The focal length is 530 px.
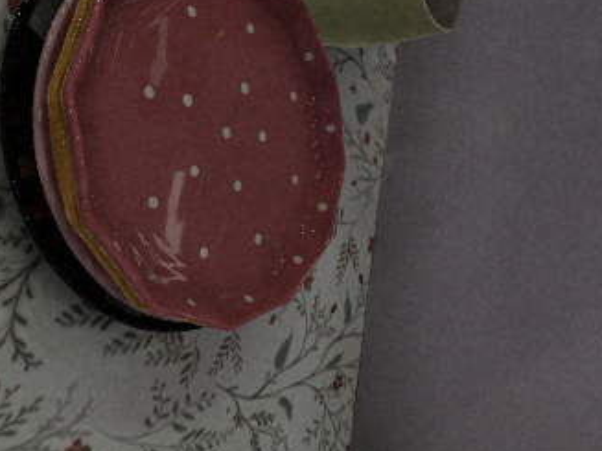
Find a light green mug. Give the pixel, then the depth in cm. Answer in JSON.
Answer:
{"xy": [383, 2], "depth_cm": 35.5}

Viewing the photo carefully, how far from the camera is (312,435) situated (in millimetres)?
452

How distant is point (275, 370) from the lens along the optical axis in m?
0.407

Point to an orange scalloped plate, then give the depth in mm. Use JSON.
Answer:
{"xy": [61, 170], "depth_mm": 202}

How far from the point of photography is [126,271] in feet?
0.702

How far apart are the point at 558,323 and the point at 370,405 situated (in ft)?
0.654

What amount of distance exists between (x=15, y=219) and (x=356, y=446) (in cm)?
45.7

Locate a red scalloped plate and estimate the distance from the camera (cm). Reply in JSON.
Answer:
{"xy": [166, 109], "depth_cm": 24.8}

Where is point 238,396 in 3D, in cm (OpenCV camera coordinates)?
(-4.7, 12.2, 37.4)

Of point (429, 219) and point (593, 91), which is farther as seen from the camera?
point (429, 219)

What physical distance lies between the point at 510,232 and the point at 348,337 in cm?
17.9

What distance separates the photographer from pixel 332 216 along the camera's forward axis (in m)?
0.340

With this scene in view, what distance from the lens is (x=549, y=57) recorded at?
20.76 inches

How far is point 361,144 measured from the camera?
49.7 cm

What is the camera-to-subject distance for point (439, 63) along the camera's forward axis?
58.8 centimetres

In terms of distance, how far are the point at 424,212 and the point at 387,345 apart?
5.66 inches

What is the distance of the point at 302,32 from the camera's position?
320mm

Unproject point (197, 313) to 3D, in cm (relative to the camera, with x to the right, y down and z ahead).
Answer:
(-5.1, 4.2, 24.9)
